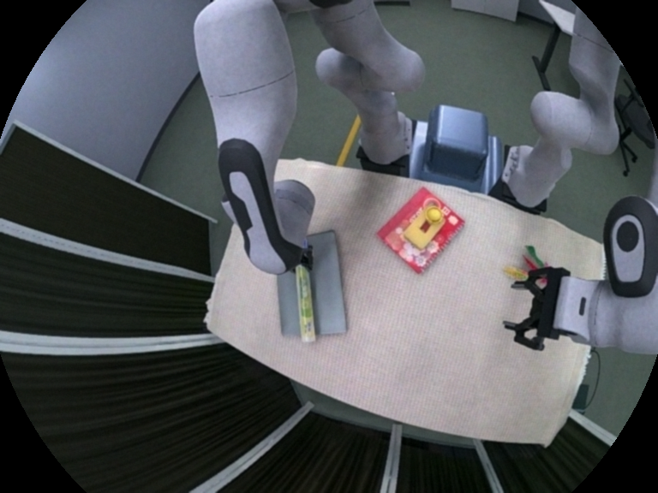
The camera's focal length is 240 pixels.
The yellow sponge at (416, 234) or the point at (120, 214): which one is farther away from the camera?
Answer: The point at (120, 214) lies farther out.
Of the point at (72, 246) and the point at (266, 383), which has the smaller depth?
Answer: The point at (72, 246) is nearer.
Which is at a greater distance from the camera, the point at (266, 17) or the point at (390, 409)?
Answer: The point at (390, 409) sits farther back.
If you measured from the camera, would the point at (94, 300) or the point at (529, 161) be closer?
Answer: The point at (529, 161) is closer to the camera.
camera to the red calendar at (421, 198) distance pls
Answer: It's about 66.9cm away.
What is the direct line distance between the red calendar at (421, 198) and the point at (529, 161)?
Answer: The distance is about 35.0cm.
